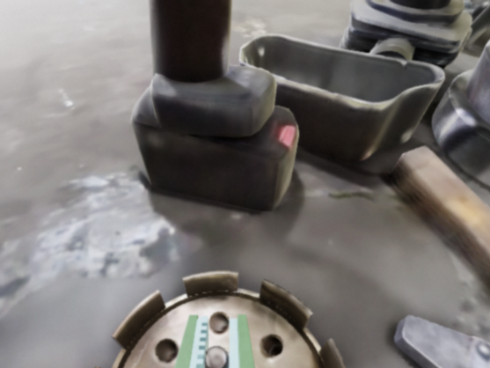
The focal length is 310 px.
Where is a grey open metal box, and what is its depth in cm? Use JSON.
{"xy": [344, 109], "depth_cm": 26.6}
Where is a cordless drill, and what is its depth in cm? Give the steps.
Pixel: (216, 149)
Endpoints: (204, 198), (231, 18)
Size in the image = √((231 - 204)² + (198 - 18)²) = 182 px
Real size ≈ 13.4 cm
Depth = focal length · real size / size in the image = 310 · 13.4 / 182 = 22.8 cm
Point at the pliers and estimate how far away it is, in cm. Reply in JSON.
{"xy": [421, 340], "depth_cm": 18.7}
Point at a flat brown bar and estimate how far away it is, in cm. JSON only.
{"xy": [482, 225], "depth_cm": 23.2}
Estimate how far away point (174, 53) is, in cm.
20.0
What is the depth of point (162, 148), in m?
0.239
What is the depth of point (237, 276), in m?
0.186
